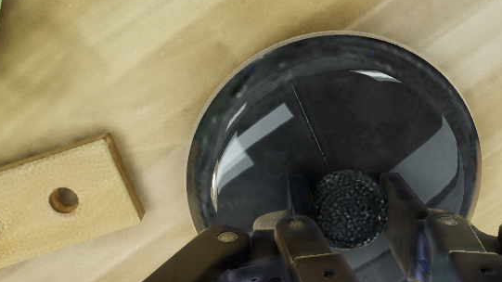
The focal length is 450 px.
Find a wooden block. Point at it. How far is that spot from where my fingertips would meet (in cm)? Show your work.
Where the fingertips would meet: pixel (341, 197), depth ~ 17.1 cm
Wooden block: pixel (33, 231), depth ~ 19.6 cm
Forward = object depth - fingertip depth = 19.6 - 17.1 = 2.5 cm
Right of the fingertips ~ -13.0 cm
Down from the fingertips ~ 2.0 cm
Distance = sqrt(forward**2 + right**2 + down**2) = sqrt(2.5**2 + (-13.0)**2 + 2.0**2) = 13.4 cm
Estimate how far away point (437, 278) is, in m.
0.112
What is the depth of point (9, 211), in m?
0.193
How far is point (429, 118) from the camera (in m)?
0.169
